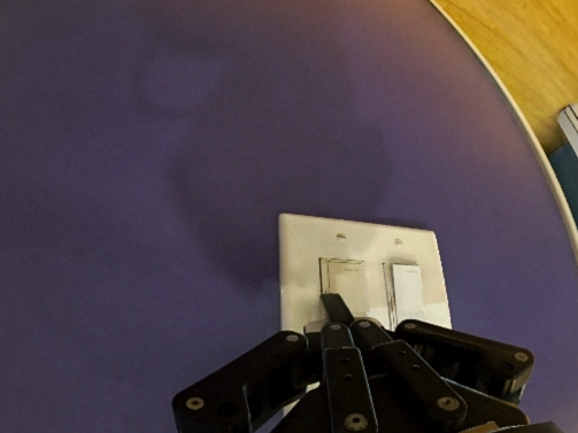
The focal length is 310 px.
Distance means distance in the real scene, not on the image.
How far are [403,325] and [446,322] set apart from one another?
0.342 ft

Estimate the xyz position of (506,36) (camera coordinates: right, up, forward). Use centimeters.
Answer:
(102.2, 85.9, 105.1)

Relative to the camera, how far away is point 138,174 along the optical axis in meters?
0.18

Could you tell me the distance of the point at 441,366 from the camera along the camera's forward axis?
108 millimetres

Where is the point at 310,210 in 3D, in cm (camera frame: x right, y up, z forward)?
(1.4, 0.4, 20.7)

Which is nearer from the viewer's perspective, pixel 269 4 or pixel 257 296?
pixel 257 296

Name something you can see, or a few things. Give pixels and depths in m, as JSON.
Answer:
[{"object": "light switch paddle", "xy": [410, 287], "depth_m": 0.193}, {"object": "white light switch", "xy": [309, 252], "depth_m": 0.186}]

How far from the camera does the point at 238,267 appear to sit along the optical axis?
173mm

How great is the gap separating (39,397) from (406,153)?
1.073ft

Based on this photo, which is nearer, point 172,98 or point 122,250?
point 122,250

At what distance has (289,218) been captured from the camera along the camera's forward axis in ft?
0.63

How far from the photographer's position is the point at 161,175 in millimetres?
184

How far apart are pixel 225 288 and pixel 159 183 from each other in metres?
0.08

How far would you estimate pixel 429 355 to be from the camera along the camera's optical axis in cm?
11.3

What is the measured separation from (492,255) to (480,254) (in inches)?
0.79

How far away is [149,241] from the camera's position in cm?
16.2

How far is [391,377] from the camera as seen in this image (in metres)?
0.08

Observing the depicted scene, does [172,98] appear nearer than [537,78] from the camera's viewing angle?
Yes
